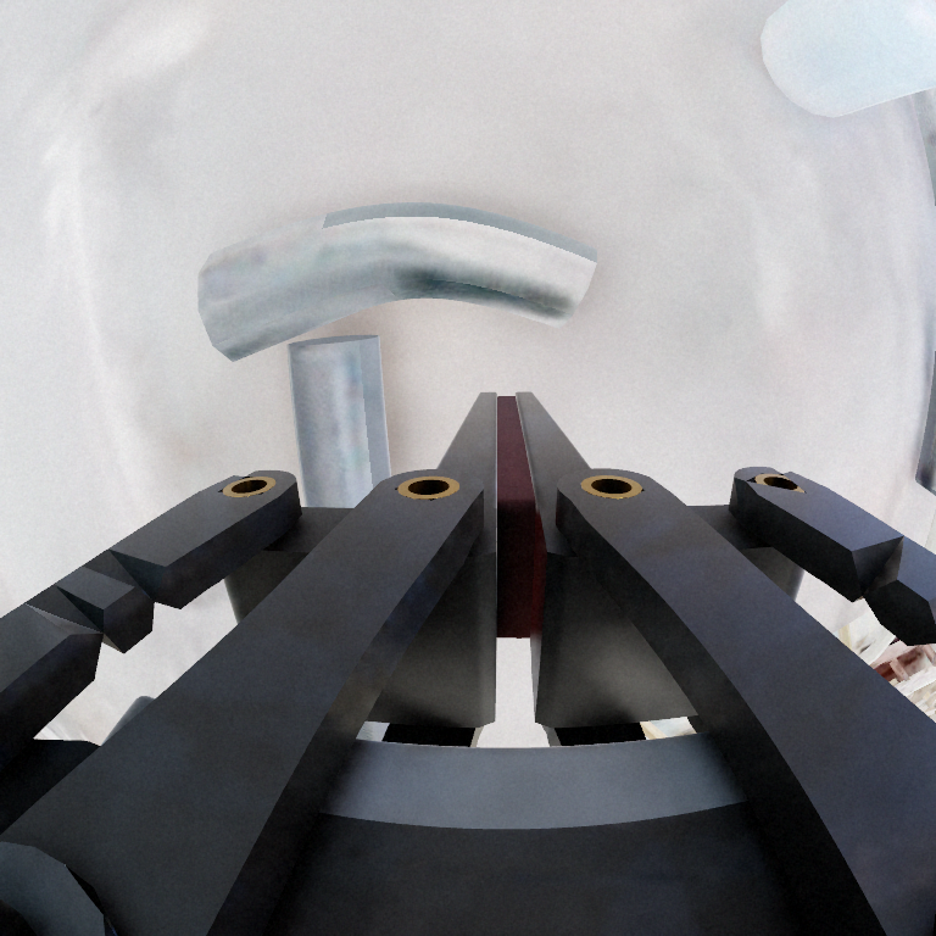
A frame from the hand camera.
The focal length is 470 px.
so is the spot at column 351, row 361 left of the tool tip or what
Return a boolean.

True

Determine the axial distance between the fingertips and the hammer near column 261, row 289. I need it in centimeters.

The fingertips would draw even with the hammer near column 261, row 289 after a forward move of 1.4 cm.

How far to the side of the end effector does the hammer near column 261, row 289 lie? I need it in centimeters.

Seen from the wrist camera, the hammer near column 261, row 289 is offset from the fingertips by 7.3 cm left.

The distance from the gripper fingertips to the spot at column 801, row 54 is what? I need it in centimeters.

The spot at column 801, row 54 is located 18.5 cm from the end effector's fingertips.

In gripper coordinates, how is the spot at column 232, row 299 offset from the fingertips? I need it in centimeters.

The fingertips will meet the spot at column 232, row 299 after a gripper-frame move of 8.3 cm left, 4.0 cm up and 1.3 cm forward.

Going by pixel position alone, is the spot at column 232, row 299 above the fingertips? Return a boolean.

True.

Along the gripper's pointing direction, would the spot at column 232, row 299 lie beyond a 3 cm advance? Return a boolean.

False

